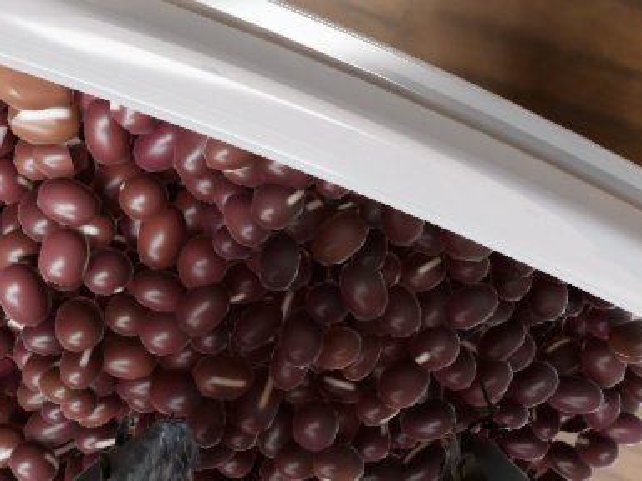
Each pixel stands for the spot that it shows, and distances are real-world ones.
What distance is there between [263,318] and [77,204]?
29mm

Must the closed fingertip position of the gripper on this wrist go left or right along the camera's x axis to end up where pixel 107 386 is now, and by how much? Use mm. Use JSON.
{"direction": "left", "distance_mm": 31}

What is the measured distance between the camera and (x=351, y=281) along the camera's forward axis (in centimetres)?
9.6

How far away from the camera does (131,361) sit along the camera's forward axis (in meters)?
0.101

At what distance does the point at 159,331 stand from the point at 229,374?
12 millimetres

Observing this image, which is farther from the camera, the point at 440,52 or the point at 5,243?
the point at 440,52

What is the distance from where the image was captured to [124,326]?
99mm

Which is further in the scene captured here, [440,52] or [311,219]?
[440,52]

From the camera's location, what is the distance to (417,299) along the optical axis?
10.3cm

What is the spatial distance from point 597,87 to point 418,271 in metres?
0.056

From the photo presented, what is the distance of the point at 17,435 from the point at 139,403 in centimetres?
2.0

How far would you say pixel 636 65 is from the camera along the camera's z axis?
123mm

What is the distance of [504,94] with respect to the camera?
0.126 m

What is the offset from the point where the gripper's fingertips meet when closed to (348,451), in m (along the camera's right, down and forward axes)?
(0.005, 0.002, 0.012)

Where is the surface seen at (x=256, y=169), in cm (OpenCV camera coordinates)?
(-0.8, -0.9, 8.8)

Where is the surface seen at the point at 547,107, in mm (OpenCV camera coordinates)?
(43, -25, 127)

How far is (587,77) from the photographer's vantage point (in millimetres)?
124

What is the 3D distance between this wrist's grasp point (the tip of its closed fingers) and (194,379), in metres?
0.022

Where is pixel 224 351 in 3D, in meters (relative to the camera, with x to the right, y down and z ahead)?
(-0.015, 0.017, 0.108)

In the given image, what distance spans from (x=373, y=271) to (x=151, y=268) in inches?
1.28

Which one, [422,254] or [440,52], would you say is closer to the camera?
[422,254]

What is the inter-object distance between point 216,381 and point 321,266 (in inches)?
0.90

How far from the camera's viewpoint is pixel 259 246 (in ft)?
0.313

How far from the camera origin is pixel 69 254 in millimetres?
90
